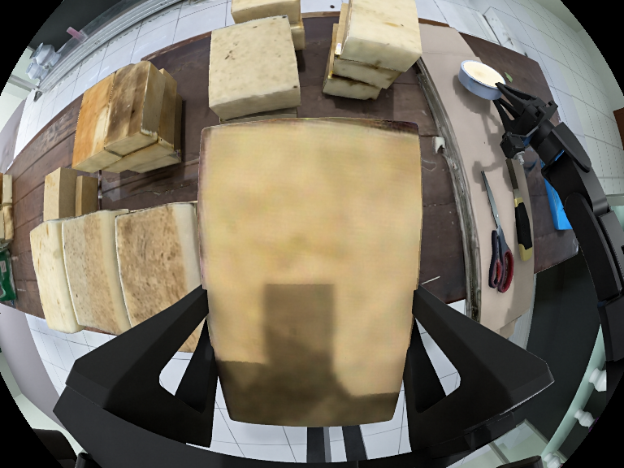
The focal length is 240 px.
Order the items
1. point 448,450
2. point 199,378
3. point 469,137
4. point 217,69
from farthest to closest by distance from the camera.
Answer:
1. point 469,137
2. point 217,69
3. point 199,378
4. point 448,450

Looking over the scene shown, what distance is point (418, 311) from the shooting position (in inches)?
3.05

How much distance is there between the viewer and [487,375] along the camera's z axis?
0.122 ft

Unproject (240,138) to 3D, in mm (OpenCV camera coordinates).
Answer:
(-26, -35, 78)

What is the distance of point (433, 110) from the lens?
1.129 feet

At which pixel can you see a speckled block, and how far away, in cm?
[246, 59], 20.1 cm

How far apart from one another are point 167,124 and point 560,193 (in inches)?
23.19

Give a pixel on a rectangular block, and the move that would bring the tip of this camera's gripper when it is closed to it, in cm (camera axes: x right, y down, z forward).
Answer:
[149,149], offset (-22.8, -14.1, 15.7)

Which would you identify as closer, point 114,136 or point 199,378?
point 199,378

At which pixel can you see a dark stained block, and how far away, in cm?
(139,120), 20.3 cm

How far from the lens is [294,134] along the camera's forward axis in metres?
0.08

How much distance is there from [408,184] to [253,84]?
8.14 inches

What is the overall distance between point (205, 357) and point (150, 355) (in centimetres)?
4.1

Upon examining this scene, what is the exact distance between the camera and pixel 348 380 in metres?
0.09

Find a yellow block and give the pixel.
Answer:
(305, 291)

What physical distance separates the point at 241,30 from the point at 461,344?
335 millimetres

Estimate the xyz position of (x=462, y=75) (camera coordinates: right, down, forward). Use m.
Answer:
(0.248, -0.261, 0.268)

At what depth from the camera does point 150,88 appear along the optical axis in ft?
0.70

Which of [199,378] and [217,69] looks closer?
[199,378]

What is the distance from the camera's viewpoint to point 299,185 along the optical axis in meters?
0.08

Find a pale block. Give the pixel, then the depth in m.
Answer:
[372, 23], 0.198 m

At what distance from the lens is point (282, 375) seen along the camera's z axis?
8.5cm
